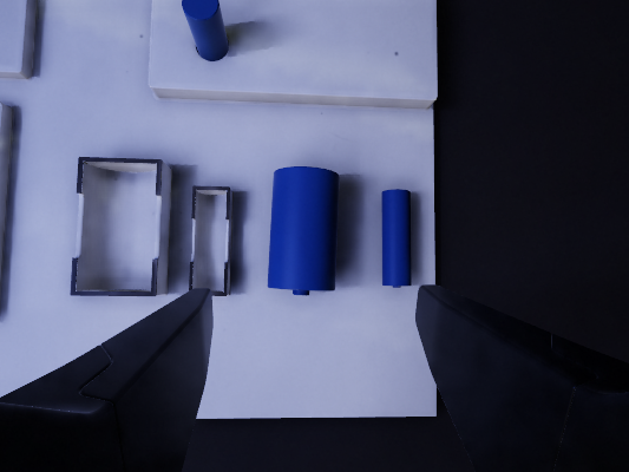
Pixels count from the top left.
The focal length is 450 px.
Q: Check whether the distance from the camera to the blue peg located at (216, 48) exceeds 90 mm.
A: Yes.
Q: Check whether the distance from the camera to point (136, 39) exceeds 500 mm.
A: No.
Q: Check whether the distance from the camera to the large blue cylinder located at (294, 216) exceeds 500 mm.
A: No.
